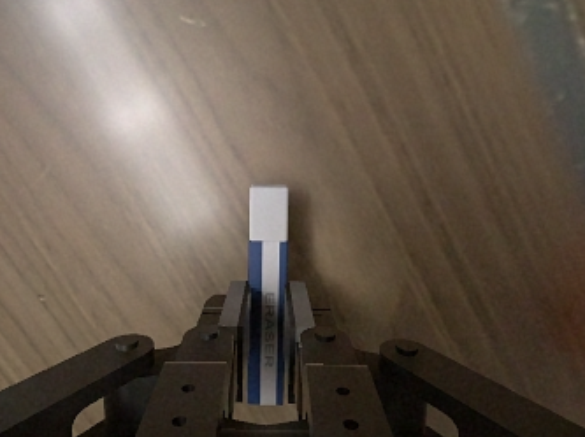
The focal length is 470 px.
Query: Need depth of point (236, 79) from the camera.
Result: 6.3 inches.
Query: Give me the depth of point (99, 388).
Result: 3.6 inches.
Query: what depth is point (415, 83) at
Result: 6.4 inches.
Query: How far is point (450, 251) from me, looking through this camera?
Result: 7.0 inches.
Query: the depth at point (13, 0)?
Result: 5.9 inches.
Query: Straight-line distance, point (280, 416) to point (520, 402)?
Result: 4.7 inches.
